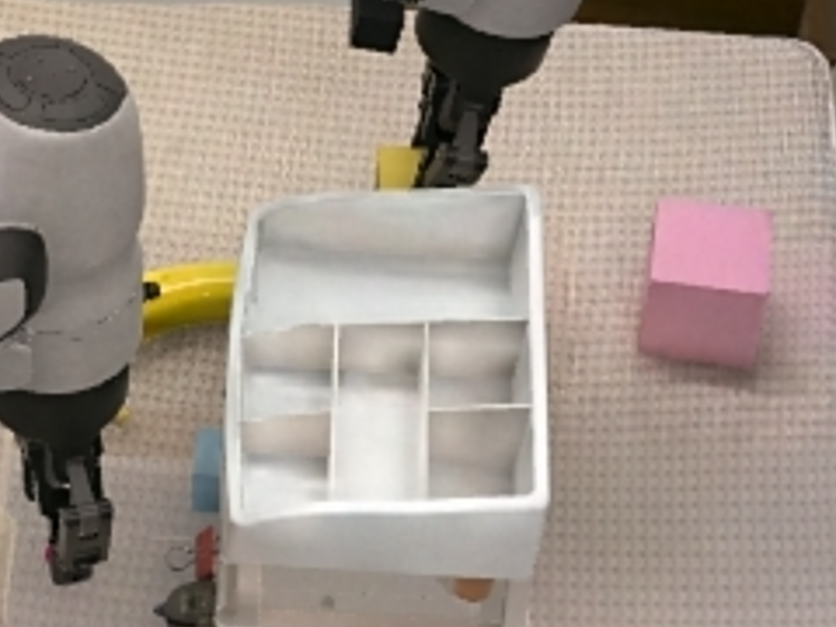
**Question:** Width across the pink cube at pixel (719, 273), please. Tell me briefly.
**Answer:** That'd be about 0.07m.

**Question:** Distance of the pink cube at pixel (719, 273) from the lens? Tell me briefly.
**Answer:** Somewhere near 1.81m.

